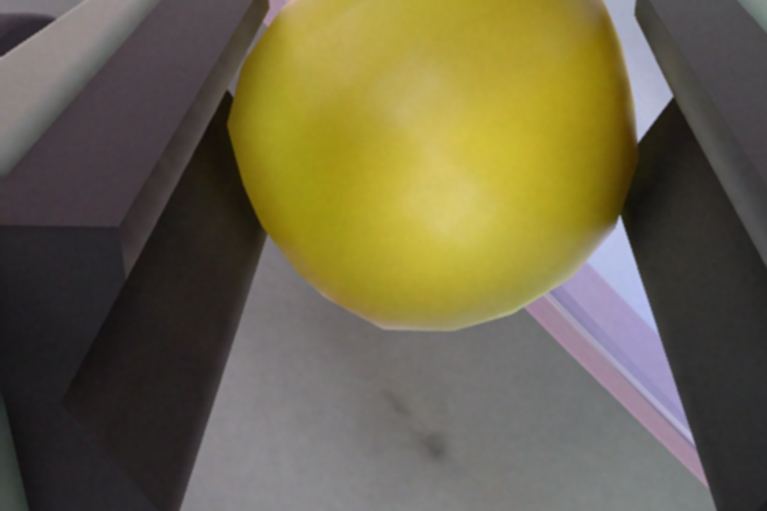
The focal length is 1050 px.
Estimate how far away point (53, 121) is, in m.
0.063
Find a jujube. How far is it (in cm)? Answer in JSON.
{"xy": [499, 176], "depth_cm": 8.2}
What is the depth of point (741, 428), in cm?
6.4
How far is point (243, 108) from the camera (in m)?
0.087
